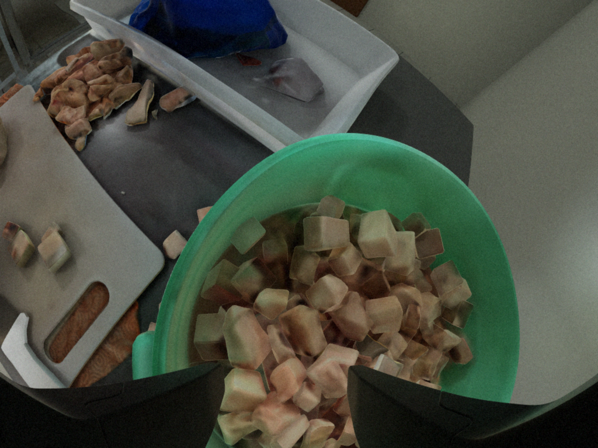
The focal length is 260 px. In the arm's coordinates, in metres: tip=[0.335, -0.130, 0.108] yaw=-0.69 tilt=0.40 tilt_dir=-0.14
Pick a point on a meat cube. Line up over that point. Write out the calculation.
Meat cube: at (270, 412)
Where the gripper would land: (251, 352)
Error right in the image: about 0.008 m
Error up in the image: about -0.032 m
Image right, in the arm's axes = (cos(yaw), sin(yaw)) = (cos(-0.69), sin(-0.69)) = (0.771, -0.637)
Image up, in the arm's axes = (-sin(yaw), cos(yaw)) = (0.637, 0.771)
Move = error right * image right + error up * image up = 0.008 * (0.771, -0.637) + (-0.032) * (0.637, 0.771) = (-0.014, -0.030) m
Target = tip + move = (0.335, -0.130) + (-0.014, -0.030) = (0.321, -0.160) m
Length of the move = sqrt((-0.014)^2 + (-0.030)^2) = 0.033 m
Already lined up (within 0.02 m)? 0.033 >= 0.02, so no
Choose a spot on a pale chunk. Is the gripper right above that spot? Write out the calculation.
Pale chunk: at (176, 248)
Where the gripper would land: (251, 352)
Error right in the image: about -0.054 m
Error up in the image: about 0.072 m
Image right, in the arm's axes = (cos(yaw), sin(yaw)) = (cos(-0.69), sin(-0.69)) = (0.771, -0.637)
Image up, in the arm's axes = (-sin(yaw), cos(yaw)) = (0.637, 0.771)
Move = error right * image right + error up * image up = -0.054 * (0.771, -0.637) + 0.072 * (0.637, 0.771) = (0.004, 0.090) m
Target = tip + move = (0.335, -0.130) + (0.004, 0.090) = (0.339, -0.040) m
Length of the move = sqrt(0.004^2 + 0.090^2) = 0.090 m
Lined up (within 0.02 m)? 0.090 >= 0.02, so no
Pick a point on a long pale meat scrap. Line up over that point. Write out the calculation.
Long pale meat scrap: at (145, 96)
Where the gripper would land: (251, 352)
Error right in the image: about -0.132 m
Error up in the image: about 0.249 m
Image right, in the arm's axes = (cos(yaw), sin(yaw)) = (cos(-0.69), sin(-0.69)) = (0.771, -0.637)
Image up, in the arm's axes = (-sin(yaw), cos(yaw)) = (0.637, 0.771)
Move = error right * image right + error up * image up = -0.132 * (0.771, -0.637) + 0.249 * (0.637, 0.771) = (0.057, 0.276) m
Target = tip + move = (0.335, -0.130) + (0.057, 0.276) = (0.392, 0.146) m
Length of the move = sqrt(0.057^2 + 0.276^2) = 0.282 m
Already lined up (within 0.02 m)? 0.282 >= 0.02, so no
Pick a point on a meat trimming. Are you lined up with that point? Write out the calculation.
Meat trimming: at (117, 57)
Where the gripper would land: (251, 352)
Error right in the image: about -0.189 m
Error up in the image: about 0.299 m
Image right, in the arm's axes = (cos(yaw), sin(yaw)) = (cos(-0.69), sin(-0.69)) = (0.771, -0.637)
Image up, in the arm's axes = (-sin(yaw), cos(yaw)) = (0.637, 0.771)
Move = error right * image right + error up * image up = -0.189 * (0.771, -0.637) + 0.299 * (0.637, 0.771) = (0.045, 0.351) m
Target = tip + move = (0.335, -0.130) + (0.045, 0.351) = (0.380, 0.221) m
Length of the move = sqrt(0.045^2 + 0.351^2) = 0.354 m
Lined up (within 0.02 m)? 0.354 >= 0.02, so no
